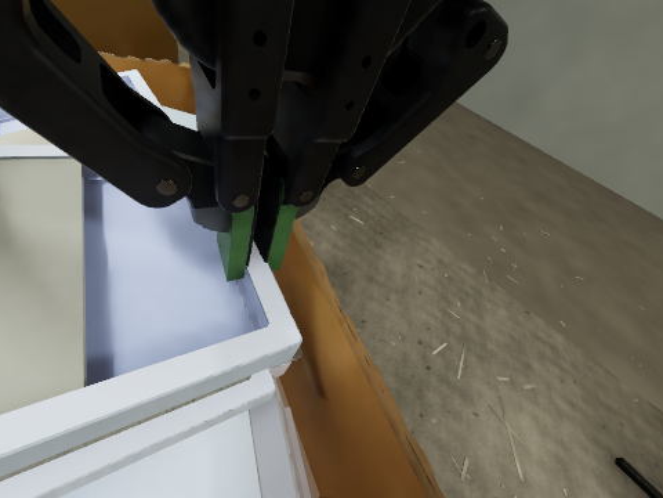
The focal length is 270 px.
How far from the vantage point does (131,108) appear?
0.064 metres

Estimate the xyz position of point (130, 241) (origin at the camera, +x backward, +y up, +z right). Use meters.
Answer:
(-0.108, 0.003, -0.087)

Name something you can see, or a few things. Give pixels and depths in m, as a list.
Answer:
- black bar (634,473): 0.944 m

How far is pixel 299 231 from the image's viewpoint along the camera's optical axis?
0.693 feet

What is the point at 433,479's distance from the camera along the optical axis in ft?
0.461

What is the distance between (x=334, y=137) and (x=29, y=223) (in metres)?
0.110

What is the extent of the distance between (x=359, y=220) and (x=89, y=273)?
4.093 ft

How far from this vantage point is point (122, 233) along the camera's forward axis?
0.360 feet

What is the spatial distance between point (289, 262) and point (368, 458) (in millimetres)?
141

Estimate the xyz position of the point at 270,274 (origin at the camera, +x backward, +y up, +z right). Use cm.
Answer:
(-10.5, -1.0, -2.5)

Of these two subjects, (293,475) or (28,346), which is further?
(293,475)

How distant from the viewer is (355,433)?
17.7 cm

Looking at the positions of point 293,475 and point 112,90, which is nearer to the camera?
point 112,90

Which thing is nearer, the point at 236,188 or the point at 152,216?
the point at 236,188

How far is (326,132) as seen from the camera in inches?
2.65

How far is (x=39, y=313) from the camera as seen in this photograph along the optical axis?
71 mm

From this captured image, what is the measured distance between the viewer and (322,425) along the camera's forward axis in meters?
0.218

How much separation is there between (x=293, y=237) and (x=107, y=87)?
157 mm
